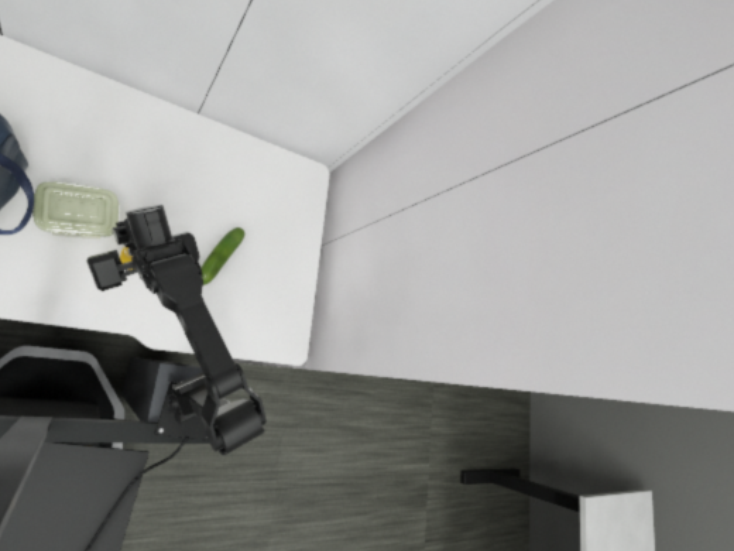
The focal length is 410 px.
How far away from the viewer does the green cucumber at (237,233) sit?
~99 centimeters
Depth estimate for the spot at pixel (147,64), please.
~87 centimeters
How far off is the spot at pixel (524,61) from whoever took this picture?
~72 centimeters
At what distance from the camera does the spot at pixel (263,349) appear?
~103 centimeters
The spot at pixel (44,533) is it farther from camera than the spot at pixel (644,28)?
yes
